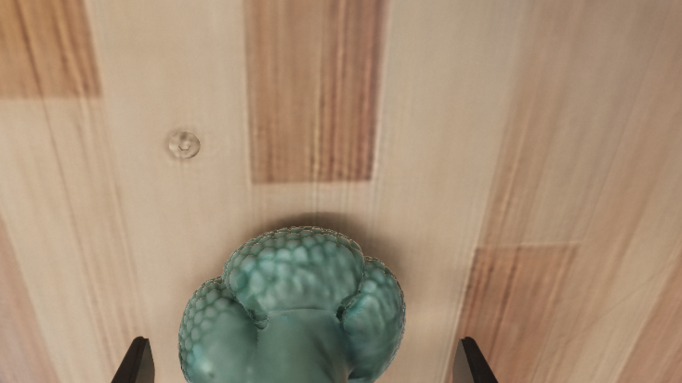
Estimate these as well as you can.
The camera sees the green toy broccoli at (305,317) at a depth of 12.2 centimeters.
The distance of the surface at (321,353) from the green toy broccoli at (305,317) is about 0.9 centimeters.
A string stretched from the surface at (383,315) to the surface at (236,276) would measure 3.4 centimeters.
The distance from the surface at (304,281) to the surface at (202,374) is 2.9 centimeters.
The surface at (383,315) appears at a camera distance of 12.9 centimeters.
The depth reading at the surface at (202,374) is 12.1 centimeters.
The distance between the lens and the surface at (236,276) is 12.5 centimeters.
